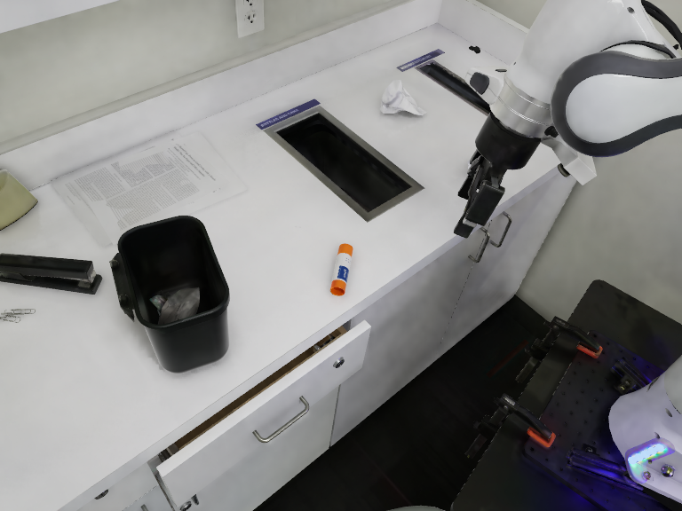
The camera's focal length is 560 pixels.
How far would I have to move to get from the printed sheet at (208, 152) to the white paper sheet at (194, 169) in a straight line?

Taking depth into account, the printed sheet at (208, 152) and the white paper sheet at (194, 169) are 5.9 cm apart.

Estimate the distance between the camera and the white crumpled paper at (391, 99).

The estimated depth of the white crumpled paper at (391, 99) from the camera is 130.7 cm.

the depth at the printed sheet at (208, 152)?

Measured from the camera, the printed sheet at (208, 152) is 120.5 cm away.

Taking 120 cm as the threshold, is the black stapler at (42, 269) beyond it from the camera? Answer yes or no.

No.

Could you estimate how far the black landfill bin at (172, 247) is from the camera?

Looking through the camera, the black landfill bin at (172, 247) is about 89.8 cm away.

How far is the white paper sheet at (194, 169) from me, looking through this camera?

Measured from the camera, the white paper sheet at (194, 169) is 116.9 cm away.

quick q: the point at (313, 139) farther from cam than the point at (162, 109)? Answer yes or no.

Yes.

Less than 80 cm from the camera: is that where the point at (272, 492) is? Answer yes or no.

No.

